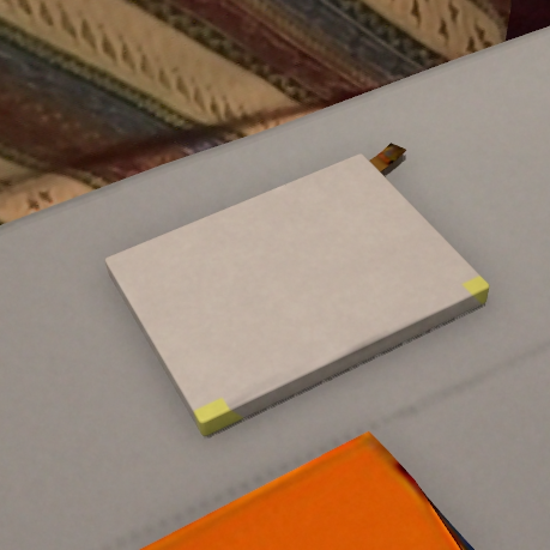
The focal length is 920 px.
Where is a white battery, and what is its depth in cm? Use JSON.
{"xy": [272, 291], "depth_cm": 21.0}
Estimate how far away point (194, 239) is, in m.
0.223
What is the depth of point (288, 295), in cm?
20.9
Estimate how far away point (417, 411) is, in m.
0.193
